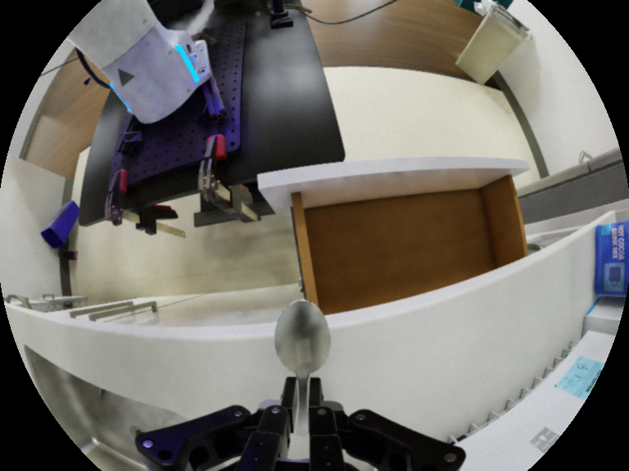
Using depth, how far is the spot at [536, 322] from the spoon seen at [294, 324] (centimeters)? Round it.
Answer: 33 cm.
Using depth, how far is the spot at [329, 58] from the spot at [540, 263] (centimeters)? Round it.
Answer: 164 cm.
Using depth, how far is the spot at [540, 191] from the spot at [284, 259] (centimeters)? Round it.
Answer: 135 cm.
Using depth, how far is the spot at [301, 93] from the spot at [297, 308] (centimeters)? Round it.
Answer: 36 cm.
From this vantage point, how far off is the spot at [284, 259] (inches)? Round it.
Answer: 40 in.
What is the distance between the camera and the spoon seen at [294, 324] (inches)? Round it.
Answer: 5 in.
